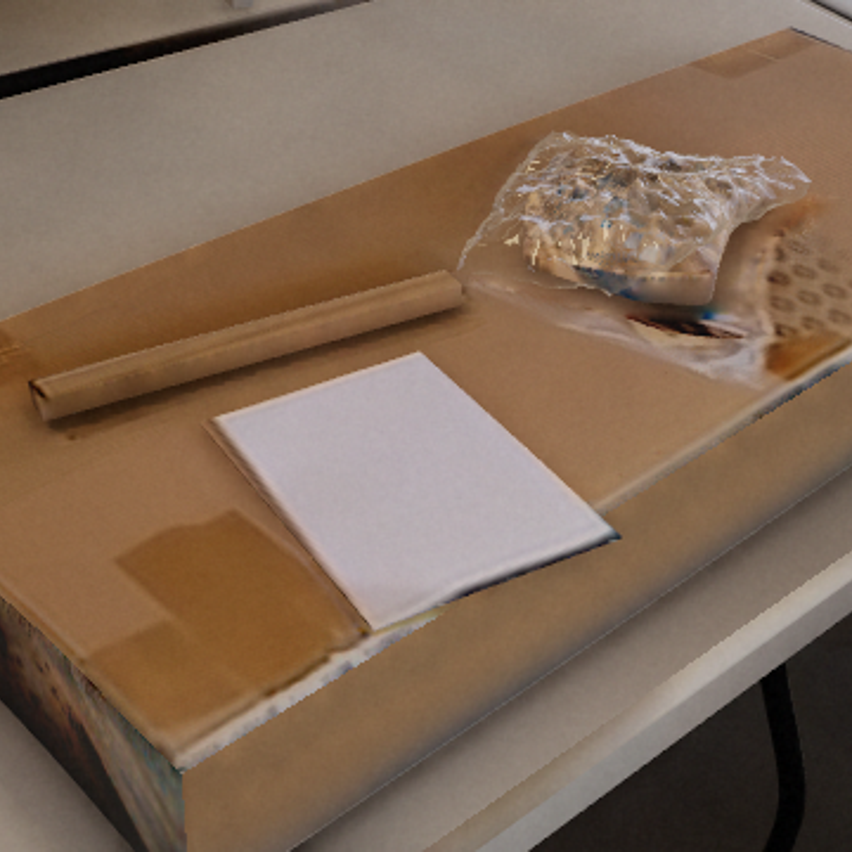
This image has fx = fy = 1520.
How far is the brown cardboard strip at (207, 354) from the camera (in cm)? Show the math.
Actual size ≈ 20.6 cm
Edges: (32, 402), (460, 285)
Apparent size = sqrt((460 - 32)^2 + (402 - 285)^2) = 444 px
Distance from the camera = focal length * actual size / apparent size = 1520 * 20.6 / 444 = 70.5 cm
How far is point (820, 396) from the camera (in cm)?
70.9
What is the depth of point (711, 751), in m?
1.602
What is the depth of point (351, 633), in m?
0.550
